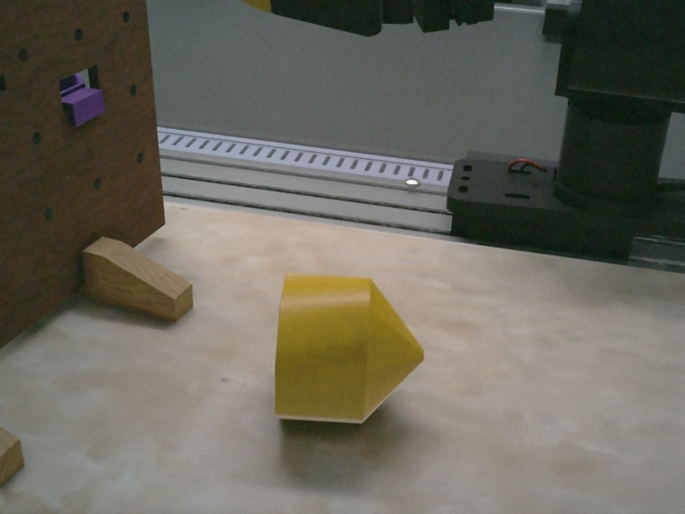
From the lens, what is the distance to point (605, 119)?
1.698ft

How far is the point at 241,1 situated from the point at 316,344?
822mm

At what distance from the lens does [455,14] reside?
271mm

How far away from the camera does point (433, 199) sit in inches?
24.10

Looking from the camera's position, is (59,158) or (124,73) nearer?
(59,158)

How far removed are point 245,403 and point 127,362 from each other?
67 mm

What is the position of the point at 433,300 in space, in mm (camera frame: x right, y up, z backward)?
(51, -25, -489)

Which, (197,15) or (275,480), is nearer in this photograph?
(275,480)

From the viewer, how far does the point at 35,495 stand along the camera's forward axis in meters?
0.348

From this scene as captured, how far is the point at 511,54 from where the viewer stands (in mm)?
940

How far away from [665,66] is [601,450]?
21.6 cm

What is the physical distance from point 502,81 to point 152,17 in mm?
421

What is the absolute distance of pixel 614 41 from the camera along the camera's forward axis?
1.549 feet

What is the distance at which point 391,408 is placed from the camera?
0.405m

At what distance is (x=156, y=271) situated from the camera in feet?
1.516

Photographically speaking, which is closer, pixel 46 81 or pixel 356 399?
pixel 356 399

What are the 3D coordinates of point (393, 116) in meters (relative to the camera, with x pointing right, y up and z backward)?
(0.045, 0.123, -0.755)

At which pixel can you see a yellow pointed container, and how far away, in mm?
(348, 316), 363 mm
